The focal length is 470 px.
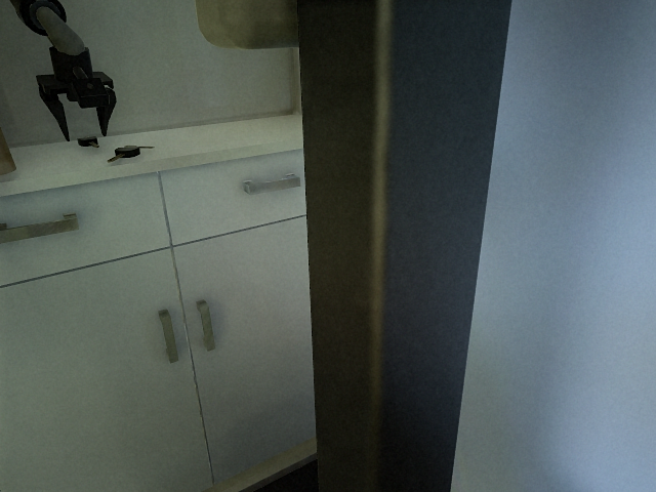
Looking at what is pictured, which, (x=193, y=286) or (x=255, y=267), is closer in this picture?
(x=193, y=286)

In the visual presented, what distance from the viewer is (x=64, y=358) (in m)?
0.764

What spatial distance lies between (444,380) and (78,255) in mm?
586

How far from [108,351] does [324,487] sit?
483mm

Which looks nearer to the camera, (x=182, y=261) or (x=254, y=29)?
(x=254, y=29)

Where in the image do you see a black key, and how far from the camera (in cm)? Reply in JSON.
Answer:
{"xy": [121, 151], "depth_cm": 72.4}

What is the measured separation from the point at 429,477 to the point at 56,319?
0.606 m

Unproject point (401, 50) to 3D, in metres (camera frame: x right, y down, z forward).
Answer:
(0.040, -0.107, 0.260)

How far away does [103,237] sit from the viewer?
730 millimetres

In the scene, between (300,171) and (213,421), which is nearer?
(300,171)

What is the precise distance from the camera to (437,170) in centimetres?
30.6

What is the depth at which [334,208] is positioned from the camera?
0.339 metres

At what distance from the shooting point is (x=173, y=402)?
905 millimetres

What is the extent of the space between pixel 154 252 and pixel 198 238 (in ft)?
0.248

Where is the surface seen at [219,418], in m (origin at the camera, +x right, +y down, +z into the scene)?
(-0.224, 0.358, 0.979)

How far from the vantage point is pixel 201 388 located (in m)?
0.928

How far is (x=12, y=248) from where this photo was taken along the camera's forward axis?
2.202 ft

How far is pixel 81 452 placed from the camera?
84.0 centimetres
